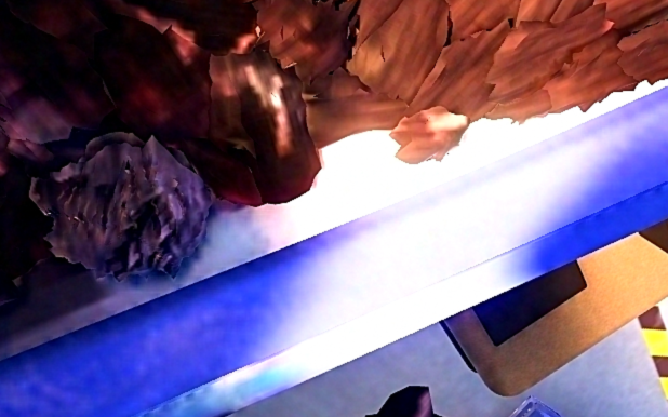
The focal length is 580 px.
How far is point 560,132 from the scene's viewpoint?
30.5cm

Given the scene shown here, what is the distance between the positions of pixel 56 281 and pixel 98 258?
0.038 metres

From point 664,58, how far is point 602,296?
554 mm

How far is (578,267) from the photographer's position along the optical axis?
2.392 feet

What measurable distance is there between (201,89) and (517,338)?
629 millimetres

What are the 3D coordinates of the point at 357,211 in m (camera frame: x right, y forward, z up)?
(0.013, 0.299, -0.001)

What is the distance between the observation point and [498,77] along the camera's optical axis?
276 mm

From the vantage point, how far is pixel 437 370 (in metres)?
1.030

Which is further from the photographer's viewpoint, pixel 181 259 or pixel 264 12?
pixel 181 259

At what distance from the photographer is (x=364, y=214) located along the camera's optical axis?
30.0 cm

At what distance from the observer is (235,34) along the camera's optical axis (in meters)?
0.254

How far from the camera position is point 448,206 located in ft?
0.959

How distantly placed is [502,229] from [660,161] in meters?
0.085

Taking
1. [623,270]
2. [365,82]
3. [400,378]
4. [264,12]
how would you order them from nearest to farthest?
1. [264,12]
2. [365,82]
3. [623,270]
4. [400,378]

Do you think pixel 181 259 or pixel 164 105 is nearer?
pixel 164 105

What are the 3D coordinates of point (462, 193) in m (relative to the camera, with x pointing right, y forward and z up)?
(0.067, 0.298, 0.008)

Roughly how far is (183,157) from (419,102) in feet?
0.376

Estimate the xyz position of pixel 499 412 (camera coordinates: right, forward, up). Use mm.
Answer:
(331, 1113, -405)

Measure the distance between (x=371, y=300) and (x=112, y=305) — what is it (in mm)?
134

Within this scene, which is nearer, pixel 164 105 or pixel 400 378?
pixel 164 105

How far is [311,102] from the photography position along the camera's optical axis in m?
0.274

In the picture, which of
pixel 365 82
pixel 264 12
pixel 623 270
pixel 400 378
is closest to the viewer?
pixel 264 12

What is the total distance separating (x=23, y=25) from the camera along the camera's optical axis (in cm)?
23.9
